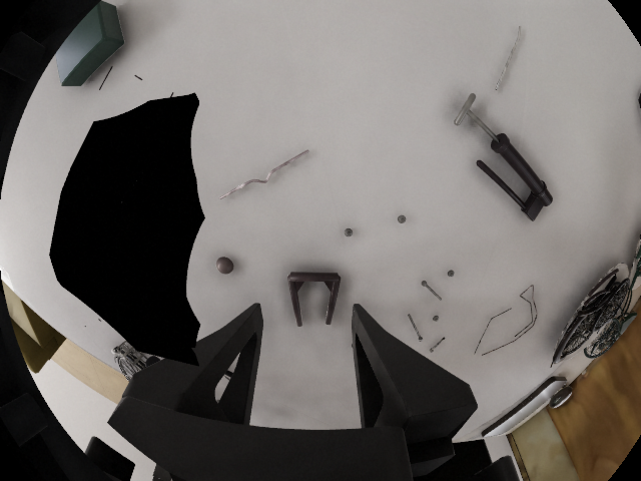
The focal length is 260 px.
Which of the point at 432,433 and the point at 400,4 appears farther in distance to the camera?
the point at 400,4

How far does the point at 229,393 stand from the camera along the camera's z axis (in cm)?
9.3

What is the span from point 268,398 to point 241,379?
0.122 metres

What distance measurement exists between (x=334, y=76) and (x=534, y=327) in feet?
0.803

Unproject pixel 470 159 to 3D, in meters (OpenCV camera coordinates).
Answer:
(0.074, -0.040, 0.109)

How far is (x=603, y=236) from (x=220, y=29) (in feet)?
1.008

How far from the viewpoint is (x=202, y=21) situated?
0.080 m

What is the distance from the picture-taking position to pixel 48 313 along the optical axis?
166 mm

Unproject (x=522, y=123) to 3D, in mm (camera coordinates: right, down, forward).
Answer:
(107, -62, 98)

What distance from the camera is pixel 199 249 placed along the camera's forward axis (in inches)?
5.10

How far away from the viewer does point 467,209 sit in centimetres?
12.0

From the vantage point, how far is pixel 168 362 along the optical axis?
0.060 metres

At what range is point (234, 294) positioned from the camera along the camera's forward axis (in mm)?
142

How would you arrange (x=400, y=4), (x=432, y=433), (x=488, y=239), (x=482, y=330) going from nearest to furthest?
(x=432, y=433) < (x=400, y=4) < (x=488, y=239) < (x=482, y=330)

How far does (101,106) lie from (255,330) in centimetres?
14.8

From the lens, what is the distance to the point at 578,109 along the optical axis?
0.290 feet

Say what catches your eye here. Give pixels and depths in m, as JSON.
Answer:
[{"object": "black model bicycle", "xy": [126, 355], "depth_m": 0.156}, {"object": "black wheel", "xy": [595, 329], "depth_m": 0.142}]

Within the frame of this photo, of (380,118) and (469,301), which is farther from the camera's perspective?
(469,301)
